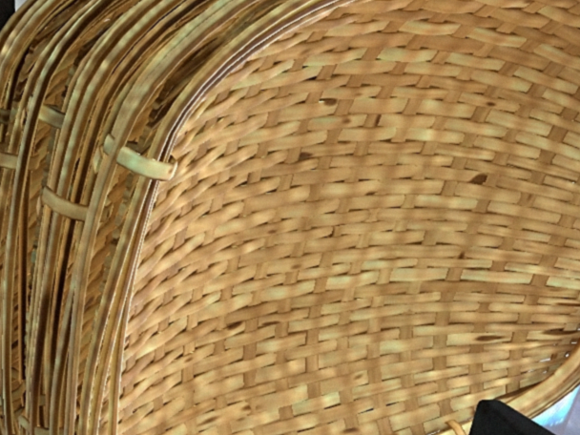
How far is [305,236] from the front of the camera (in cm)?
20.6

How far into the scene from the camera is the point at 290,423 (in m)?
0.219

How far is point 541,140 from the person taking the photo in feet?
0.741

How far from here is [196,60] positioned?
0.119m

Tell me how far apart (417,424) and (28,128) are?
0.159 metres

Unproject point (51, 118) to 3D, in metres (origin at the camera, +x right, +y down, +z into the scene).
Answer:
(-0.040, -0.017, 0.132)

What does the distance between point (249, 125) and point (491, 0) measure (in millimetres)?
61

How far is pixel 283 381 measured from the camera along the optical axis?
22.1 cm

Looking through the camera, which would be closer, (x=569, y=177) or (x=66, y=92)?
(x=66, y=92)

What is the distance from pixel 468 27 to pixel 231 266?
79 millimetres

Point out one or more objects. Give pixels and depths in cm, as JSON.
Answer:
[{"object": "tan wicker basket", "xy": [47, 116], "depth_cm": 13.2}]

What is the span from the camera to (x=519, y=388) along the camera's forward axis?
255 millimetres

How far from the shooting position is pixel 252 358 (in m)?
0.212

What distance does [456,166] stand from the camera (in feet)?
0.737

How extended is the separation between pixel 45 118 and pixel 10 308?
0.038m

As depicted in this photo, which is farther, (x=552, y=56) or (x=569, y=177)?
(x=569, y=177)

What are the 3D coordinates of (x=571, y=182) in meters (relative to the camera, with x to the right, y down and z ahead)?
(0.080, -0.010, 0.234)
